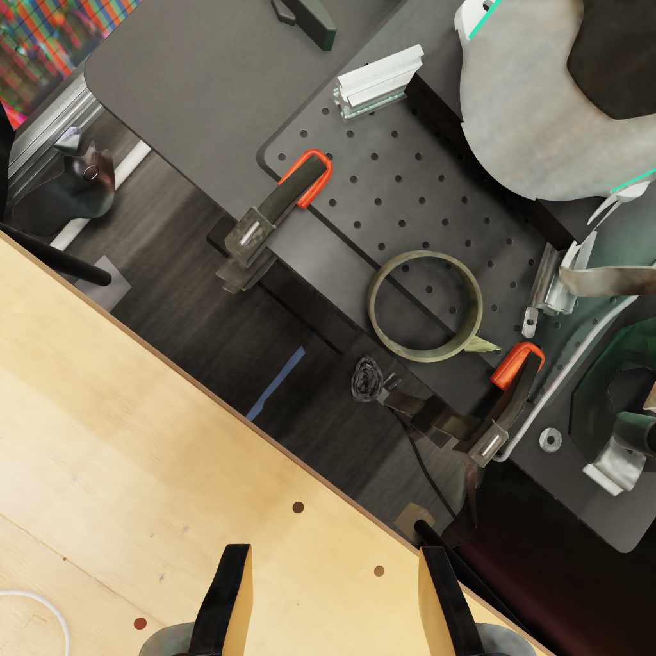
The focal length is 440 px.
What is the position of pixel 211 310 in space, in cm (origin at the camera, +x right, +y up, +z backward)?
(-30.6, 4.6, -115.8)

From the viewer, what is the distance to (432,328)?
368 mm

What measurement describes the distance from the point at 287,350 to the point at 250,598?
1.063 m

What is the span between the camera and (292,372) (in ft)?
3.899

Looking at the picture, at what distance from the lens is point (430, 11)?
0.361 m

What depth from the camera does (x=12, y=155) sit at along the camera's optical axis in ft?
3.312

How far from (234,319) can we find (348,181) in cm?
86.7

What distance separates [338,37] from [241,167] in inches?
5.37

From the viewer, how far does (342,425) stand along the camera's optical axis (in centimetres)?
120.6

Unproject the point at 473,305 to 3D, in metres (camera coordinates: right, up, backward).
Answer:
(0.110, 0.017, -0.335)

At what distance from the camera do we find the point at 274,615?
1.061ft

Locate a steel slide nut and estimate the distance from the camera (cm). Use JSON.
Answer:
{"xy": [530, 332], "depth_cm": 36.2}

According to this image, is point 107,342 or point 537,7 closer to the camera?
point 537,7

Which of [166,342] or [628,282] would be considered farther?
[166,342]

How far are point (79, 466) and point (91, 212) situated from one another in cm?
84.1

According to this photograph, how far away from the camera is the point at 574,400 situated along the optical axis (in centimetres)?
38.2

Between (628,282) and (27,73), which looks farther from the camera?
(27,73)

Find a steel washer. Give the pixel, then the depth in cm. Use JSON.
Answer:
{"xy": [541, 440], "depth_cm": 37.8}

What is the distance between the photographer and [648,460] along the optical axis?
39.2 centimetres
